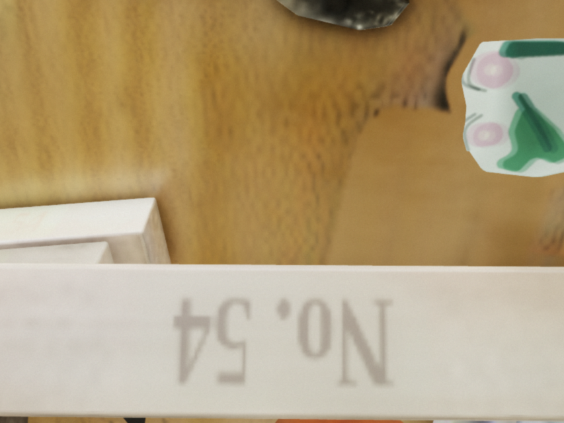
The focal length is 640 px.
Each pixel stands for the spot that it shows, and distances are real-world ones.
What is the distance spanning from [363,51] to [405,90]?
0.038ft

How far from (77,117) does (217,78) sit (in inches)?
1.19

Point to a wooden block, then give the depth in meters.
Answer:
[79,312], 0.062 meters

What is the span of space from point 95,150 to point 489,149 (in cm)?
8.3

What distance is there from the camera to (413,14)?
0.118 m

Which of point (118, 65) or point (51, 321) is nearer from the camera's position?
point (51, 321)

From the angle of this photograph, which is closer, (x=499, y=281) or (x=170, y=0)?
(x=499, y=281)

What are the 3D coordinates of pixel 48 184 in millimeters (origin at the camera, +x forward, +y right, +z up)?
(139, -50, 6)

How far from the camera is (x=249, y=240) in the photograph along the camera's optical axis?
0.476ft

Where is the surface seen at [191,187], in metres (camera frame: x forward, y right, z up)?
(0.138, -0.020, 0.005)

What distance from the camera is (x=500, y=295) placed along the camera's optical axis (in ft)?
0.198

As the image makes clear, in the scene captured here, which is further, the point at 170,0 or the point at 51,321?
the point at 170,0

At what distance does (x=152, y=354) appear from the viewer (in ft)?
0.199

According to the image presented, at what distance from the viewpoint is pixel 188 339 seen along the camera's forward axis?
6.1 centimetres

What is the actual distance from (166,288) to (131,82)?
7.5cm

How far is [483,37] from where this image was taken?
120 millimetres

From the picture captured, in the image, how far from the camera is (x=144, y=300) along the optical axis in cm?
6.1

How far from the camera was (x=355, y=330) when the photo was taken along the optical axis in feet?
0.198
